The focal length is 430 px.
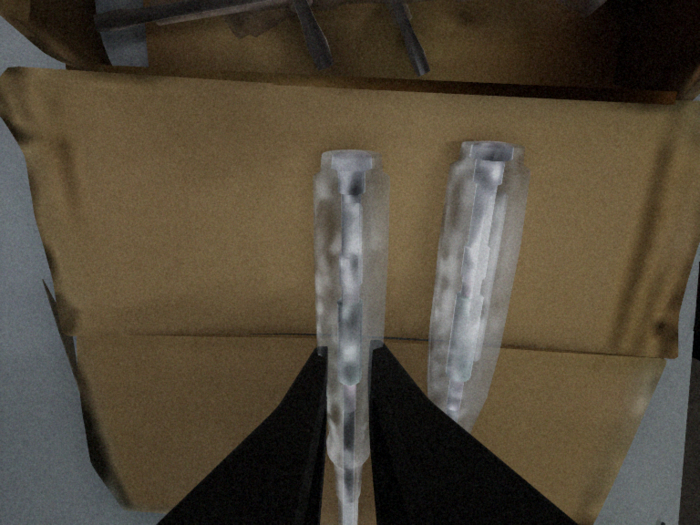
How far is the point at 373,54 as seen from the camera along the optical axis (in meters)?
0.139

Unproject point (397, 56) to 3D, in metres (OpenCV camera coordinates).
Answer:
(0.016, -0.067, 0.139)

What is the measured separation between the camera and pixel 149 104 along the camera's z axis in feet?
0.314

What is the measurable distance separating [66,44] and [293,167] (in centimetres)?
6.0

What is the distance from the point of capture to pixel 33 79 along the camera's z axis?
93mm

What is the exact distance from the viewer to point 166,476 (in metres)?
0.142

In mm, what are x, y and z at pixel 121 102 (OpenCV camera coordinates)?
(-51, -36, 95)

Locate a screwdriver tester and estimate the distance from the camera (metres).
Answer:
(366, 191), 0.085 metres

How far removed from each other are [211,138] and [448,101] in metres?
0.054

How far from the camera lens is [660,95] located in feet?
0.279

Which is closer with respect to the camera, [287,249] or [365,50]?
[287,249]

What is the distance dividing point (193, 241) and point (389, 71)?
84mm

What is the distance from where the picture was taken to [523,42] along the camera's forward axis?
5.48 inches

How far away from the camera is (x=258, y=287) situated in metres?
0.117

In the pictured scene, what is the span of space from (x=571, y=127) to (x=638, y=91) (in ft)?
0.042

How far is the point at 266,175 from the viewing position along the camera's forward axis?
103mm

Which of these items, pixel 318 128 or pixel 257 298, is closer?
pixel 318 128
